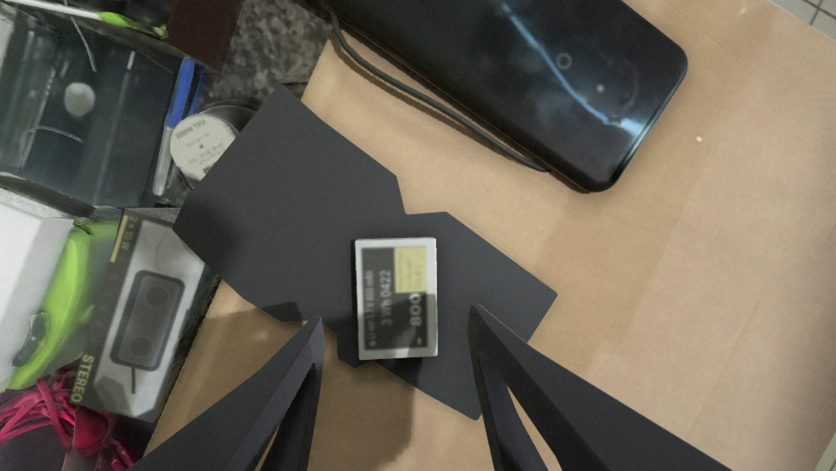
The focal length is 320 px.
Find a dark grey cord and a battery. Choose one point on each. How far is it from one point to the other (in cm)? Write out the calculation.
Dark grey cord: pixel (349, 51), depth ≈ 12.5 cm
Battery: pixel (394, 328), depth ≈ 13.4 cm
Gap in the image plane ≈ 11.2 cm
Depth gap = 13.4 − 12.5 = 0.9 cm
Total distance = √(gap in the image plane² + depth gap²) = √(11.2² + 0.9²) = 11.2 cm
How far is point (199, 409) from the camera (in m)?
0.138
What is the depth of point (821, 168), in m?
0.152
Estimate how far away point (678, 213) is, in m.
0.148
